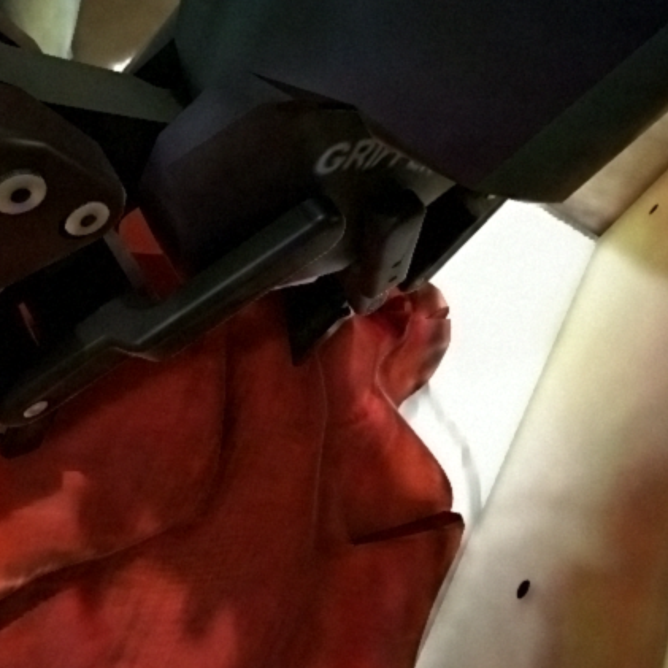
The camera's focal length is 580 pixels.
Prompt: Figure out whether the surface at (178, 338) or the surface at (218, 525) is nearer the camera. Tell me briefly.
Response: It's the surface at (178, 338).

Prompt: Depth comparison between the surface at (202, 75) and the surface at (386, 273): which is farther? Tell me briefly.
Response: That's the surface at (386, 273).

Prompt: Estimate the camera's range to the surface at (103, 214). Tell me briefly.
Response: 66 millimeters, roughly.

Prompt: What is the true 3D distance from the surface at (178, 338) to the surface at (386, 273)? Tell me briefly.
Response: Looks like 56 millimeters.

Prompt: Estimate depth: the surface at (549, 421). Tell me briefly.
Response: The depth is 282 millimeters.

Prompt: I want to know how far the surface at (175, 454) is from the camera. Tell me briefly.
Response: Estimated at 143 millimeters.

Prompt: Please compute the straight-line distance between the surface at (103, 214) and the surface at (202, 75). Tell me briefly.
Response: Roughly 22 millimeters in a straight line.

